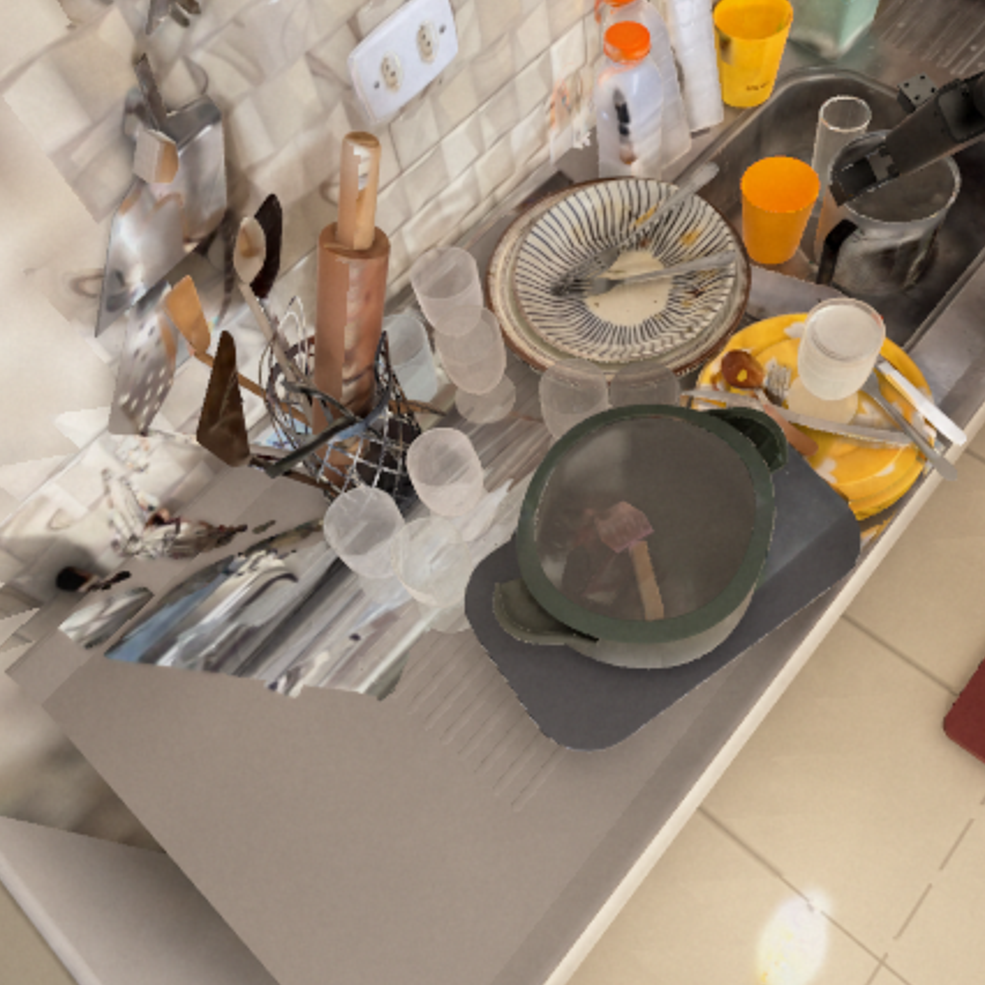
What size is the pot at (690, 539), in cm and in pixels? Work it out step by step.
Actual span ≈ 19.7 cm
Edge pixels: (518, 523), (774, 523)
Span in the image = 774 - 518 = 256 px
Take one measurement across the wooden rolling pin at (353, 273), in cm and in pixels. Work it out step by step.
Actual span ≈ 5.5 cm
Edge pixels: (316, 272), (387, 274)
Span in the image = sqrt((387 - 316)^2 + (274 - 272)^2) = 71 px
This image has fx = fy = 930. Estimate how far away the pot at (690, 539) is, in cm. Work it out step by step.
Depth = focal length * actual span / span in the image = 930 * 19.7 / 256 = 71.6 cm
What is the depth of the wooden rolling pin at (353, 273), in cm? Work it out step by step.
Depth = focal length * actual span / span in the image = 930 * 5.5 / 71 = 72.0 cm
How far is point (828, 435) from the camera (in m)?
0.90
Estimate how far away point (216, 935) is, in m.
1.16
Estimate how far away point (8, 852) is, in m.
0.89
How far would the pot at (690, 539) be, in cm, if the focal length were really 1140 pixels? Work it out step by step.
Depth = focal length * actual span / span in the image = 1140 * 19.7 / 256 = 87.7 cm
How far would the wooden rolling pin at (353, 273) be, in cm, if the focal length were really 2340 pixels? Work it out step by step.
Depth = focal length * actual span / span in the image = 2340 * 5.5 / 71 = 181.3 cm
